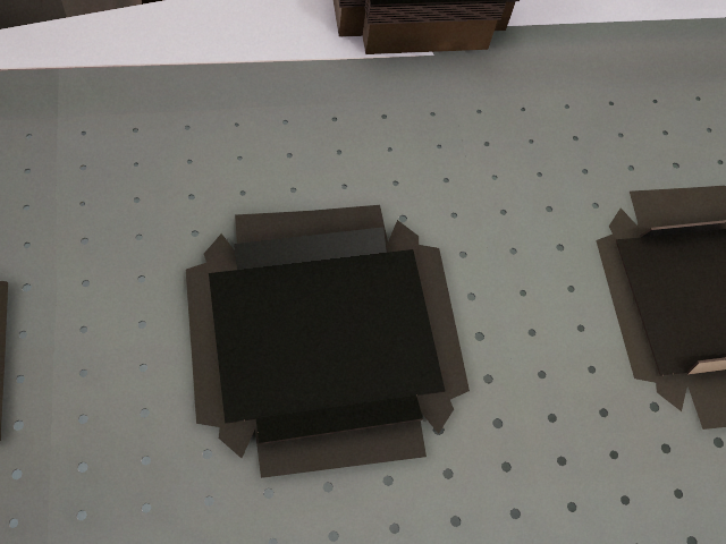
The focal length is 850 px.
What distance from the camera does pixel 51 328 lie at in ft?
1.52

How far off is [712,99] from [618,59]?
0.224ft

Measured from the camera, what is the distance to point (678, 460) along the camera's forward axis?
464mm

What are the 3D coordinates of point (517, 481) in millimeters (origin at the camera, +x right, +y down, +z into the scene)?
(82, 110, 450)

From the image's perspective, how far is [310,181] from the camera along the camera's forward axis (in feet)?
1.71

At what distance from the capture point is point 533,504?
44.6 centimetres

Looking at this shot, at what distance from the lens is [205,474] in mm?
437

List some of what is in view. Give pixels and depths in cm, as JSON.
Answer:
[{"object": "black box blank", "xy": [306, 337], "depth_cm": 47.2}]

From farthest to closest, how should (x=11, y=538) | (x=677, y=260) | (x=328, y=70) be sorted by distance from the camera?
(x=328, y=70) → (x=677, y=260) → (x=11, y=538)

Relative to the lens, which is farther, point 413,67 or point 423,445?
point 413,67

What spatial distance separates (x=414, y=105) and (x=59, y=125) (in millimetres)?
222

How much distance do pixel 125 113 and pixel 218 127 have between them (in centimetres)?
5.8

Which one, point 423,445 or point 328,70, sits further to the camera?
point 328,70

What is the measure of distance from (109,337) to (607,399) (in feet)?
0.91

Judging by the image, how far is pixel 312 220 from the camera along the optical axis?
1.662 feet

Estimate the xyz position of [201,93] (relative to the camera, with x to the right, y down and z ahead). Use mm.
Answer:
(-103, -113, 542)

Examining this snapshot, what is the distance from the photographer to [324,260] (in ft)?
1.62

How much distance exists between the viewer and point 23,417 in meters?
0.44
